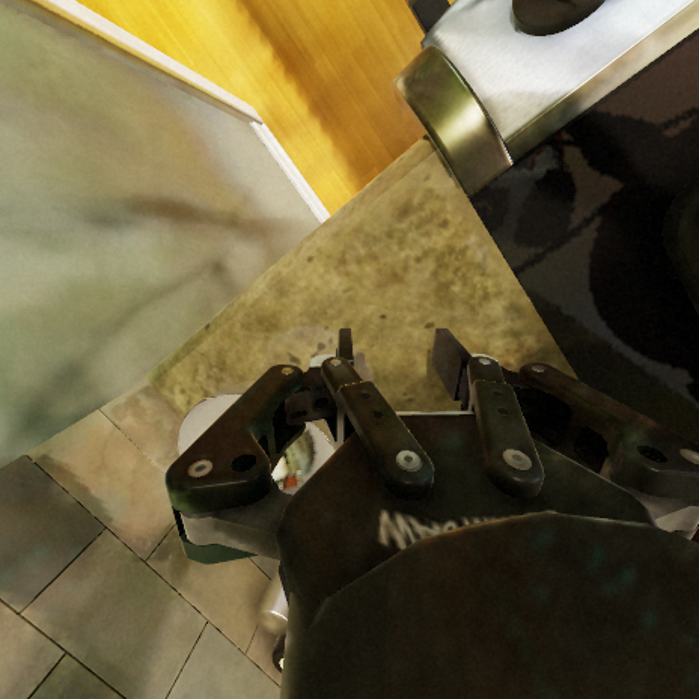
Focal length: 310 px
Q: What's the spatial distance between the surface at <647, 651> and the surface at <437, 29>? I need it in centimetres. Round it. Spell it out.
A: twenty-seven centimetres
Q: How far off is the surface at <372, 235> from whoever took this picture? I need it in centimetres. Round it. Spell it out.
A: twenty centimetres
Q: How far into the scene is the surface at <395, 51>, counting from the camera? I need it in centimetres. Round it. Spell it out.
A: eighty-four centimetres
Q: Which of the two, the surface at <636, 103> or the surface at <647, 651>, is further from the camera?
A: the surface at <636, 103>
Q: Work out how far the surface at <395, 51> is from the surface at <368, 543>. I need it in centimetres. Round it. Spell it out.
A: one hundred nineteen centimetres
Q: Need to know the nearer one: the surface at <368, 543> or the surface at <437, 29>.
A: the surface at <368, 543>
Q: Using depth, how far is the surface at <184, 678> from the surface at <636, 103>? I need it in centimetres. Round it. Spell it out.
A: forty-two centimetres
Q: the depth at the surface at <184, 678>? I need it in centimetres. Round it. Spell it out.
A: twenty-two centimetres
